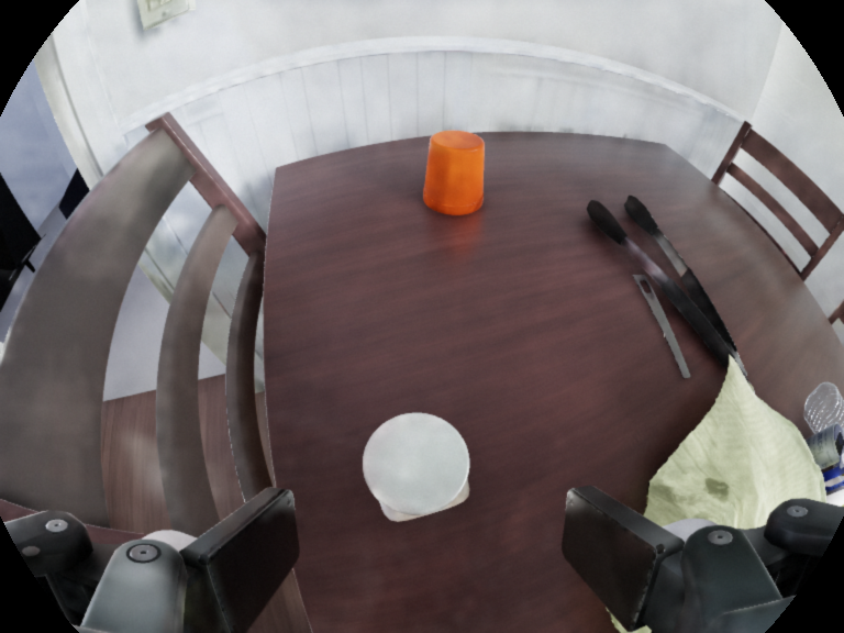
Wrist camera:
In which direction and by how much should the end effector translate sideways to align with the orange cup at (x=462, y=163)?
Best guess: 4.1 centimeters right.
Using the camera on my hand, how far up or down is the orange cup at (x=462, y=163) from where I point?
I'd say 25.0 centimeters up.
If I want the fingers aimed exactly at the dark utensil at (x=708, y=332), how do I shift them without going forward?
Adjust 30.9 centimeters right and 6.0 centimeters up.
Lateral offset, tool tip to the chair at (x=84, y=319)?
23.1 centimeters left to line up with the chair at (x=84, y=319).
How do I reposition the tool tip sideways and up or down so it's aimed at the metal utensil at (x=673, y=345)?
That's 25.7 centimeters right and 4.8 centimeters up.
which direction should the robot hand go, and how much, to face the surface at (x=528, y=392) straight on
It needs 8.2 centimeters right and 1.5 centimeters up.
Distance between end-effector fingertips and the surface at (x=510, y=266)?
Something like 28.3 centimeters.
